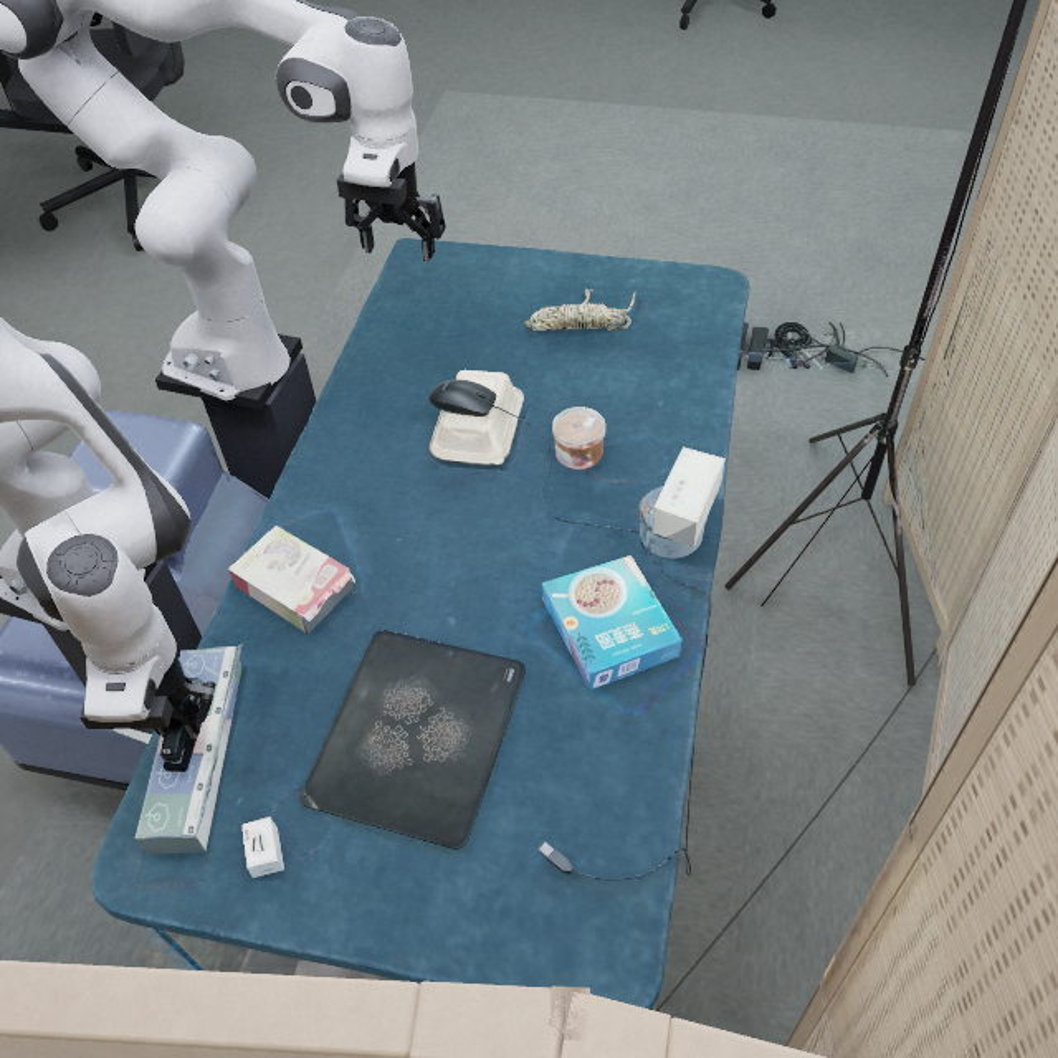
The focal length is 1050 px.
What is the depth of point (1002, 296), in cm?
192.9
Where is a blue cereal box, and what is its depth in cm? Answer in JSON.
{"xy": [586, 604], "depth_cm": 147.0}
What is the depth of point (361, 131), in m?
1.400
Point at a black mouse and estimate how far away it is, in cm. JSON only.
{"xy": [448, 397], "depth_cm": 168.0}
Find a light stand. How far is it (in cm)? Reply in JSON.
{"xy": [886, 427], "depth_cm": 227.2}
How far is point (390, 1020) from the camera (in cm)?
25.7
